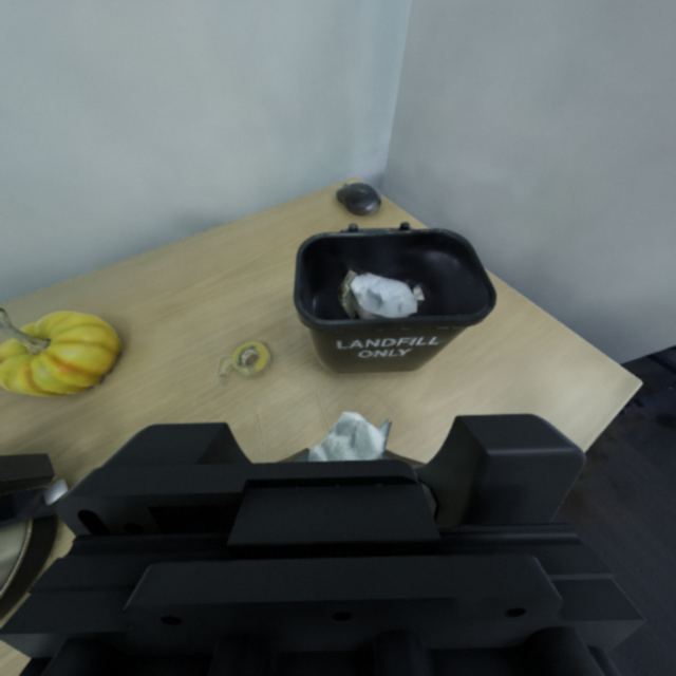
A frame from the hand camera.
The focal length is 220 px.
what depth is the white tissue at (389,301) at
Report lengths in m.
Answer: 0.277 m
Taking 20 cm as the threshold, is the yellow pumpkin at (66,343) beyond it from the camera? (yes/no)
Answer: yes
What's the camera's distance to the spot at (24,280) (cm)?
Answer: 47.3 cm
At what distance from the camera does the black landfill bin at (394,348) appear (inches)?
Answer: 9.7 in
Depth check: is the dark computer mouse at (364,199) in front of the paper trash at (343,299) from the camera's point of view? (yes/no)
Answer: no
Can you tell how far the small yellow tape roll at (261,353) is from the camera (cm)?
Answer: 34.0 cm
